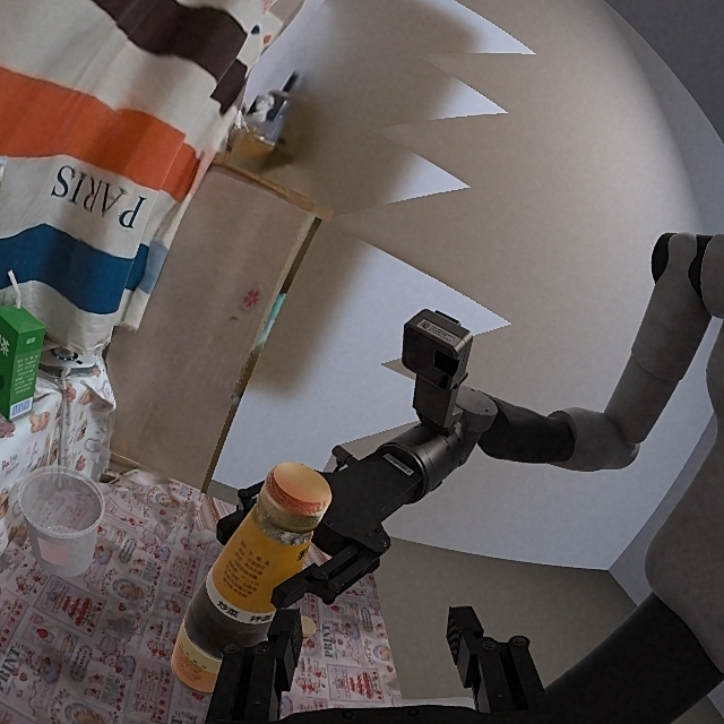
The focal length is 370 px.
How far are the pincers' tips from the spot at pixel column 603, row 459? Tell me briefly.
About 45 centimeters straight-line.
The translucent plastic cup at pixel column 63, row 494 right of the gripper? (yes/no)
no
do i go right to grab the spot at pixel column 16, row 393? (yes/no)
no
What's the straight-line gap from fingertip to the spot at pixel column 192, row 655? Tell me briefly.
About 18 centimeters straight-line.
Tell me how far into the scene the translucent plastic cup sits, measured from the camera. Tell me briefly.
33 centimeters, roughly.
Operator here: in the gripper camera, should I jog up or down to aim at the spot at pixel column 16, row 393? Tell me briefly.
Direction: up.
